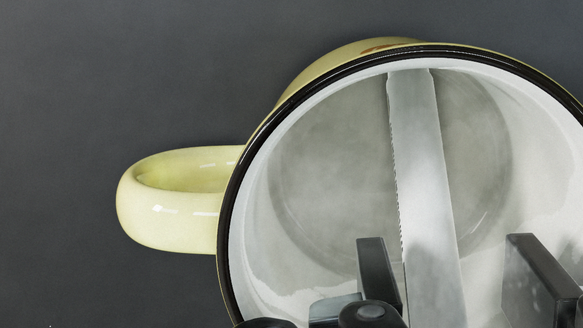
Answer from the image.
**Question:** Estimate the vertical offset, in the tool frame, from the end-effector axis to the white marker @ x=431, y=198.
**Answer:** Up: 0.5 in

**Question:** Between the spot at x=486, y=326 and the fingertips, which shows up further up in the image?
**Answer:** The fingertips

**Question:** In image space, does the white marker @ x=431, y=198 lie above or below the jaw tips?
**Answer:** Above

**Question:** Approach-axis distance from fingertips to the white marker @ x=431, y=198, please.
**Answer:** Approx. 0.6 in

